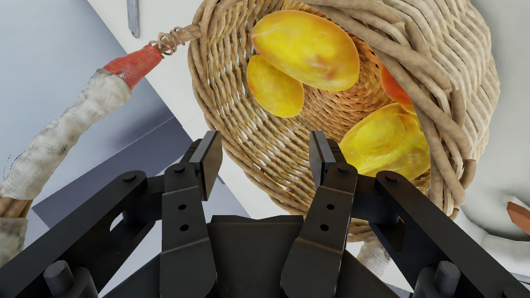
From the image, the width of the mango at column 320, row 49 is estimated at 5.1 cm.
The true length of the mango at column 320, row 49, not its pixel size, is 9.5 cm.
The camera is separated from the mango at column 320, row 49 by 18.0 cm.
